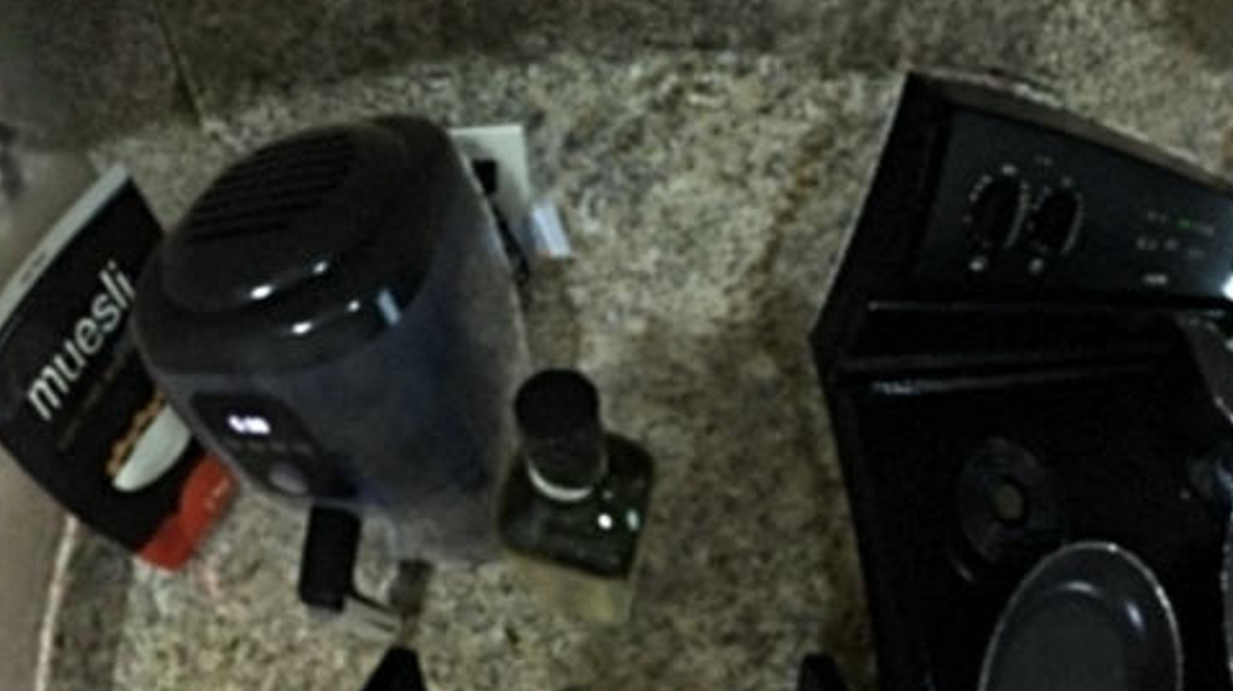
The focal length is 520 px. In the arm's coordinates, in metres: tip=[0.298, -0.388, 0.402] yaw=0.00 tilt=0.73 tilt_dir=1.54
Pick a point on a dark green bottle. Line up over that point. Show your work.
Dark green bottle: at (535, 522)
Spot straight below the gripper: (617, 675)
Offset right in the picture ≈ -0.036 m
Offset up in the picture ≈ 0.065 m
Picture right, in the arm's axes = (cos(yaw), sin(yaw)) = (cos(0.00), sin(0.00)) = (1.000, 0.000)
Picture up, in the arm's axes = (-sin(yaw), cos(yaw)) = (0.000, 1.000)
Move = offset right × picture right + offset up × picture up = -0.036 × (1.000, 0.000) + 0.065 × (0.000, 1.000) = (-0.036, 0.065) m
Target = tip + move = (0.298, -0.388) + (-0.036, 0.065) = (0.262, -0.323) m
Distance to move = √((-0.036)² + 0.065²) = 0.074 m
Already lined up (within 0.02 m)? 0.074 ≥ 0.02, so no
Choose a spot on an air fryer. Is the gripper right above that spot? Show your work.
Air fryer: at (326, 377)
Spot straight below the gripper: (617, 675)
Offset right in the picture ≈ -0.133 m
Offset up in the picture ≈ 0.109 m
Picture right, in the arm's axes = (cos(yaw), sin(yaw)) = (cos(0.00), sin(0.00)) = (1.000, 0.000)
Picture up, in the arm's axes = (-sin(yaw), cos(yaw)) = (0.000, 1.000)
Move = offset right × picture right + offset up × picture up = -0.133 × (1.000, 0.000) + 0.109 × (0.000, 1.000) = (-0.133, 0.109) m
Target = tip + move = (0.298, -0.388) + (-0.133, 0.109) = (0.165, -0.279) m
Distance to move = √((-0.133)² + 0.109²) = 0.172 m
Lined up (within 0.02 m)? 0.172 ≥ 0.02, so no
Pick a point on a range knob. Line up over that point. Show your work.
Range knob: at (1064, 215)
Spot straight below the gripper: (617, 675)
Offset right in the picture ≈ 0.360 m
Offset up in the picture ≈ 0.263 m
Picture right, in the arm's axes = (cos(yaw), sin(yaw)) = (cos(0.00), sin(0.00)) = (1.000, 0.000)
Picture up, in the arm's axes = (-sin(yaw), cos(yaw)) = (0.000, 1.000)
Move = offset right × picture right + offset up × picture up = 0.360 × (1.000, 0.000) + 0.263 × (0.000, 1.000) = (0.360, 0.263) m
Target = tip + move = (0.298, -0.388) + (0.360, 0.263) = (0.658, -0.125) m
Distance to move = √(0.360² + 0.263²) = 0.446 m
Already lined up (within 0.02 m)? 0.446 ≥ 0.02, so no
